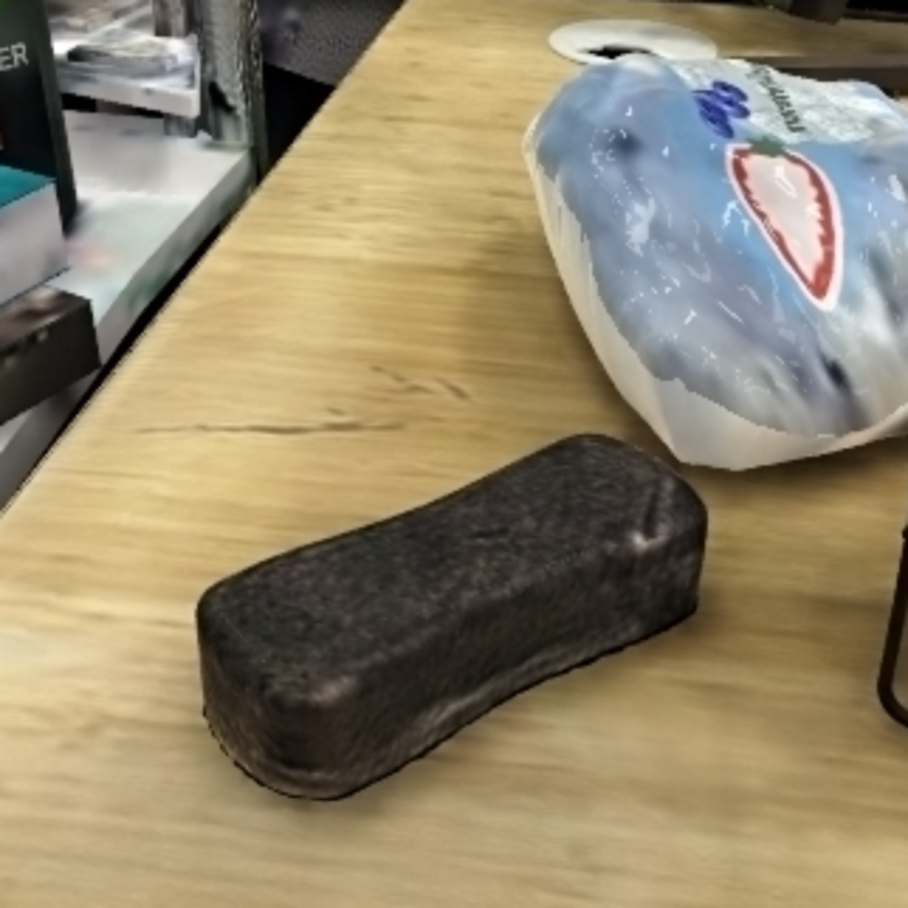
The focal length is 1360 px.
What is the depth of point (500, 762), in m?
0.303
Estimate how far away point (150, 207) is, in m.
0.671
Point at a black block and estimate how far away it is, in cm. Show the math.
Pixel: (551, 559)
Edge pixels: (208, 726), (690, 485)
Size in the image = √((690 − 208)² + (726 − 485)²) = 539 px
Physical size ≈ 12.9 cm
Depth = focal length × physical size ÷ size in the image = 1360 × 12.9 ÷ 539 = 32.5 cm
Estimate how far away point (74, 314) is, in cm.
51.7
